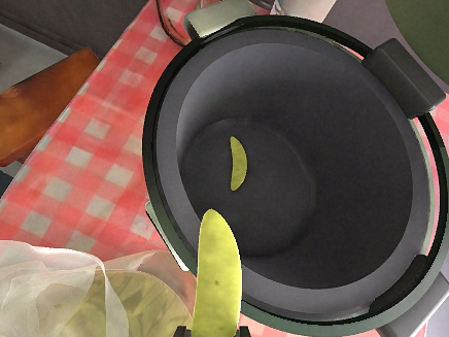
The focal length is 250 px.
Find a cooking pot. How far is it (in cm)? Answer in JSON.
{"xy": [340, 133], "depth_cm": 31.9}
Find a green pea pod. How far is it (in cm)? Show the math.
Pixel: (218, 305)
Edges: (195, 298), (240, 302)
Size in pixels = sqrt((240 - 195)^2 + (302 - 298)^2) = 45 px
Physical size: about 2.4 cm
Distance = focal length * physical size / size in pixels = 250 * 2.4 / 45 = 13.3 cm
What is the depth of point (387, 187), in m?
0.257
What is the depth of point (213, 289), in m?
0.133
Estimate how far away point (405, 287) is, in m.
0.198
